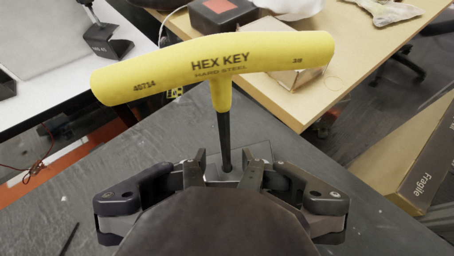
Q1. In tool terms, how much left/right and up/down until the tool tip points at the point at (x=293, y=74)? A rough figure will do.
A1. Right 11cm / up 9cm.

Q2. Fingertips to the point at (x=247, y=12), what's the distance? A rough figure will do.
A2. Roughly 32cm.

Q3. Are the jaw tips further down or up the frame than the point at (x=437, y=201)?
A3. Up.

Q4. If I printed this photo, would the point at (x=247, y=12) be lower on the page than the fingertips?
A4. No.

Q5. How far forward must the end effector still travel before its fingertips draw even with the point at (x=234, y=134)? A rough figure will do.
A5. Roughly 11cm.

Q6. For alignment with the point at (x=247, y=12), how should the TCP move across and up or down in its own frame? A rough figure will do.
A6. Right 5cm / up 22cm.

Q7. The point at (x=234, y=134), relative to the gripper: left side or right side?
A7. Right.

